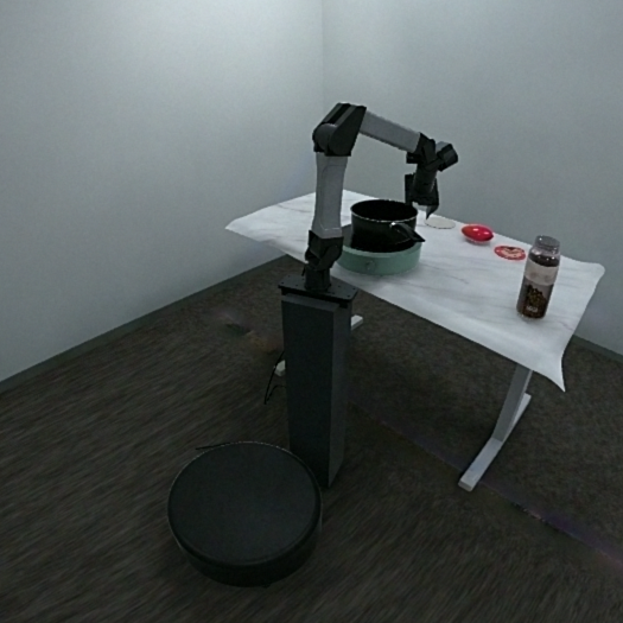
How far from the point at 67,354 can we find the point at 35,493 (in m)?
0.855

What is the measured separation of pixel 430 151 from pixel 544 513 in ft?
4.074

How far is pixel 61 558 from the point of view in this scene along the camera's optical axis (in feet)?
3.569

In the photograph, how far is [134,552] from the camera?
3.784ft

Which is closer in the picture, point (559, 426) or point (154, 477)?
point (154, 477)

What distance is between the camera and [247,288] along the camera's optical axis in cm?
261.9

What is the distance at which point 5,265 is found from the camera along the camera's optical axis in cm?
158.9

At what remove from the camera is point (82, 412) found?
1682mm

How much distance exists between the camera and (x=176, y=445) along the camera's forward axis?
5.122ft

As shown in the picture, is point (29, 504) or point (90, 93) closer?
point (29, 504)

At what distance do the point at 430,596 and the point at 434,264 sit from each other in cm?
99.4

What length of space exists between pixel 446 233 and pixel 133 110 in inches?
59.79

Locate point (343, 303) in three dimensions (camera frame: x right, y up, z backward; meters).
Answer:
(0.078, 0.020, -1.046)

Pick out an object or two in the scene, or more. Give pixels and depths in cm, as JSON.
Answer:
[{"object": "black cooking pan", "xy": [377, 214], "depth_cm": 131.2}, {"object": "clear bottle", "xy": [531, 306], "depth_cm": 94.6}]

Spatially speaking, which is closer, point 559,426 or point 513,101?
point 559,426

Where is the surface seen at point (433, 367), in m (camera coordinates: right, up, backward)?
(0.573, -0.264, -1.957)

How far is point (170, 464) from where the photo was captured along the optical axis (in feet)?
4.854

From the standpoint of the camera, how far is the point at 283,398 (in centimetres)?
180.3
